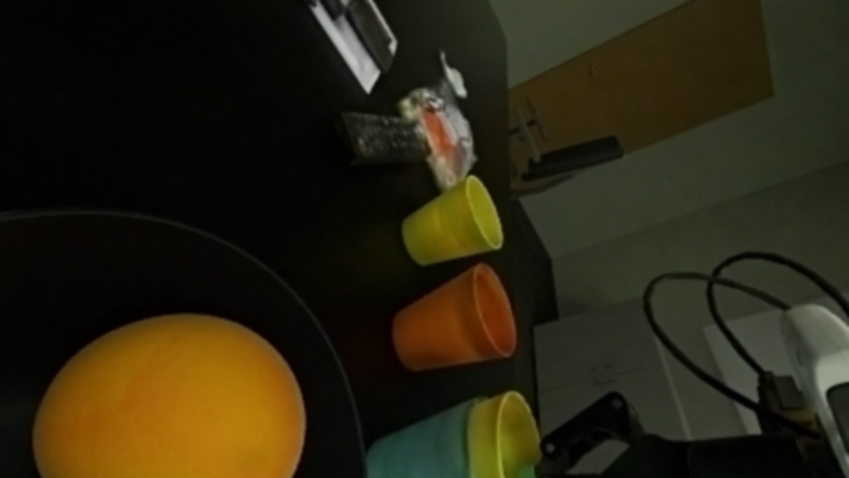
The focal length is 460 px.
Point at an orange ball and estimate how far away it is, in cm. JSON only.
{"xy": [127, 435], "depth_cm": 11.2}
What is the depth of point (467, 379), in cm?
49.1
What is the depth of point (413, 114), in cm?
56.9
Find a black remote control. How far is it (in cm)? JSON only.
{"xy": [357, 129], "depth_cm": 42.6}
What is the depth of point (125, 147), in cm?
23.4
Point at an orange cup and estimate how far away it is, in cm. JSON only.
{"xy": [449, 310], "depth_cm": 36.1}
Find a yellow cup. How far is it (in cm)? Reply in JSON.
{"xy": [440, 236], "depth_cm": 44.6}
